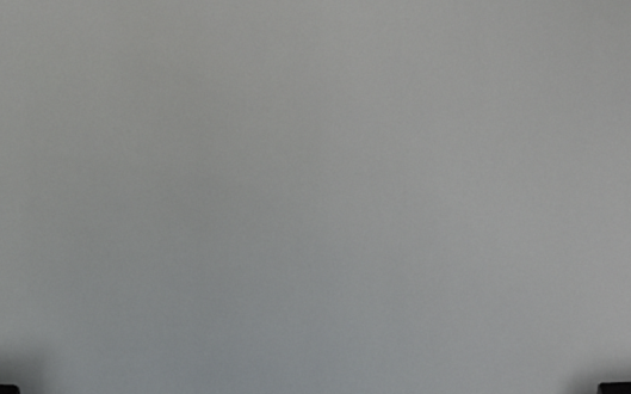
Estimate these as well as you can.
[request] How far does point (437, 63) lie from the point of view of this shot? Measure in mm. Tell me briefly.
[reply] The distance from the camera to point (437, 63) is 104 millimeters.
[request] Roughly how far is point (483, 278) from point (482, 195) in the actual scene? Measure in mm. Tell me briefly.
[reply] A string stretched from point (483, 278) to point (482, 195) would measure 7 millimeters.
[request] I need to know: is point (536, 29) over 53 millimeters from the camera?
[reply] Yes
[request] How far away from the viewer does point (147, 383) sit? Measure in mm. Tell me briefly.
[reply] From where the picture was taken, point (147, 383) is about 102 millimeters away.
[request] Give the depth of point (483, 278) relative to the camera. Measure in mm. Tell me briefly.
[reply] Point (483, 278) has a depth from the camera of 103 millimeters.
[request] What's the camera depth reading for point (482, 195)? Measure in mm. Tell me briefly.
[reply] The range from the camera to point (482, 195) is 103 millimeters.
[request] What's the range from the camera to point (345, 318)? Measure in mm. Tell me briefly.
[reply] Point (345, 318) has a depth from the camera of 102 millimeters.
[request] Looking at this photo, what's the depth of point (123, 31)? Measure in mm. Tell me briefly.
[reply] From the lens, point (123, 31) is about 104 millimeters away.
